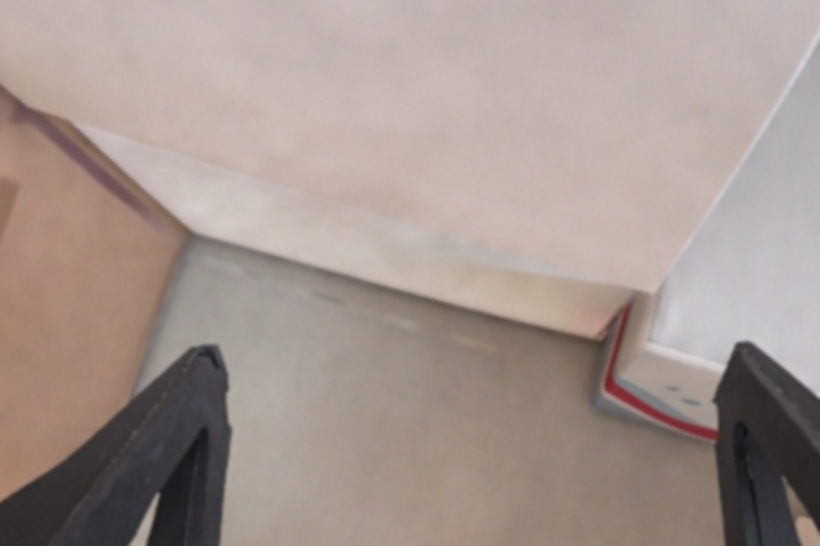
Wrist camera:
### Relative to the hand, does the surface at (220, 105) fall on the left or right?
left

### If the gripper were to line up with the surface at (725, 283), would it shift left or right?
right

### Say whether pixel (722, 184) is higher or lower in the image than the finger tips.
higher

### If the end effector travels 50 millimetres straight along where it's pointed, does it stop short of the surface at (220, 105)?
yes

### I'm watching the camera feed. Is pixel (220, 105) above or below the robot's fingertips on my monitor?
above

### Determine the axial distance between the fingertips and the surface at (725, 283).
0.128 metres

